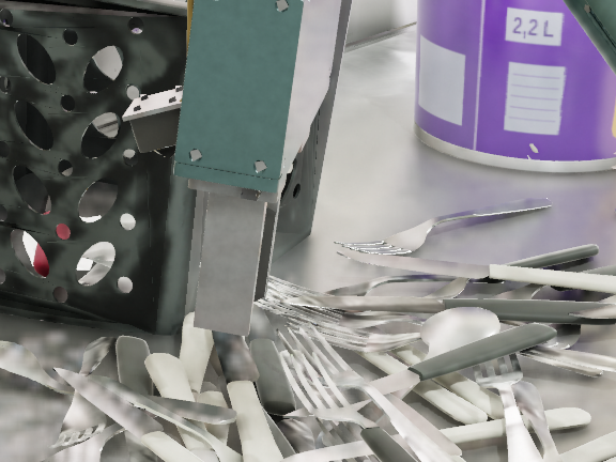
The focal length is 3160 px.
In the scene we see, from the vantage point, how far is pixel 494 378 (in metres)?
1.613

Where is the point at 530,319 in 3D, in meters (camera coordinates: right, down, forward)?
(0.119, 0.047, 1.687)

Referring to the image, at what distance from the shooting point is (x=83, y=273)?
173.8 centimetres

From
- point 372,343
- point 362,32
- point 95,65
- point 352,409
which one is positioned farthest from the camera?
point 362,32

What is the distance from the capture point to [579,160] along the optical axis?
6.523 feet

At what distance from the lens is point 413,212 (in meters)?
1.895

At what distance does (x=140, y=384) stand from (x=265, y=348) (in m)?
0.088

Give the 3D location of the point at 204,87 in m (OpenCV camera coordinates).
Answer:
(-0.041, -0.058, 1.269)

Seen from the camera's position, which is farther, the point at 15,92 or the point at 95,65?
the point at 95,65

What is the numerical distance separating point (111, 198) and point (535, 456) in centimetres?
43.7

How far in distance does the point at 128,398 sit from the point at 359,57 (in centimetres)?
73.0

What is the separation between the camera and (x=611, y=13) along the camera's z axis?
1.221 metres

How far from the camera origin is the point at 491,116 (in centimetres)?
198.1

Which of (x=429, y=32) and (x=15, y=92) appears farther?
(x=429, y=32)

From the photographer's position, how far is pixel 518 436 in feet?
5.026

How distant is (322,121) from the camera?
1.810 meters

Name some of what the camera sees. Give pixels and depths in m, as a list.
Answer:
- beige handled knife (117, 403): 1.521 m
- dark handled knife (422, 371): 1.580 m
- metal utensil (9, 354): 1.587 m
- silver fork (386, 340): 1.650 m

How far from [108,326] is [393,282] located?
18.6cm
